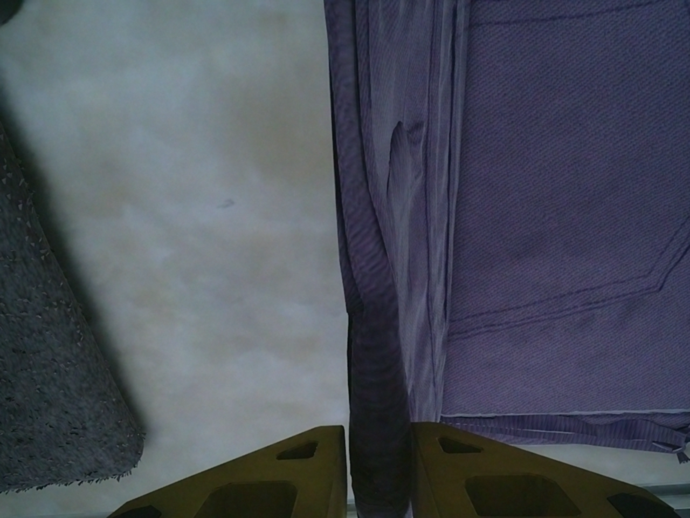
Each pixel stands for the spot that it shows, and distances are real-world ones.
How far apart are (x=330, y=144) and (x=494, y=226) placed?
71mm

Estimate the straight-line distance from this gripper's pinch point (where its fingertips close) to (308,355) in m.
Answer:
0.163

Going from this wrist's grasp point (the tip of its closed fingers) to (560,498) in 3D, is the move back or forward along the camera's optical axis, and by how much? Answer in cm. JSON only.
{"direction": "back", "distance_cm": 3.0}

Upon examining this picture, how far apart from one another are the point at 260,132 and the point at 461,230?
87mm

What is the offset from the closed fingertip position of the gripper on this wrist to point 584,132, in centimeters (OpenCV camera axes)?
(7.8, -7.7, 9.6)

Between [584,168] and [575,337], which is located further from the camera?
[575,337]

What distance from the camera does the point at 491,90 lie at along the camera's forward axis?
18.8 centimetres

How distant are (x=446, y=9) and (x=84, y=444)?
23.8cm

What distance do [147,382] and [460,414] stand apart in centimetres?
15.4

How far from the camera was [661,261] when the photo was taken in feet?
0.683

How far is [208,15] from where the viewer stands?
0.195 meters

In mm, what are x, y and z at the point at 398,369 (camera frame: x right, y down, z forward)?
(8, 16, 81)

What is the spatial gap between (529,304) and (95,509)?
0.899 ft

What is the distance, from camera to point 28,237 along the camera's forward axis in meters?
0.216

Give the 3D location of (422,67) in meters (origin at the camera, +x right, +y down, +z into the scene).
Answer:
(0.019, -0.047, 0.132)

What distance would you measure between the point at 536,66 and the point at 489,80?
16 millimetres

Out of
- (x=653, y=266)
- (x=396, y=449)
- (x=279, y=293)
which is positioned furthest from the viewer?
(x=279, y=293)

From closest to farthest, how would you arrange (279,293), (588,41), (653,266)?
1. (588,41)
2. (653,266)
3. (279,293)

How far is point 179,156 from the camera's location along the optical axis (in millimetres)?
219

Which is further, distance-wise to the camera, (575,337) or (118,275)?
(118,275)

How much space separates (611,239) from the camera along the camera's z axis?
0.677 feet

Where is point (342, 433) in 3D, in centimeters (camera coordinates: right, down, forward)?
(0.0, 2.8, 8.7)

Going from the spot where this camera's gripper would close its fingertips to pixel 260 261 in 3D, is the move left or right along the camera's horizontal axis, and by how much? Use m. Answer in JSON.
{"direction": "left", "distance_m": 0.043}

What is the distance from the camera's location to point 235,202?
22.5cm

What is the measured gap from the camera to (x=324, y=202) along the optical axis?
0.725ft

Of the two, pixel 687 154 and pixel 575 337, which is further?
pixel 575 337

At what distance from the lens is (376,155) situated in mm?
92
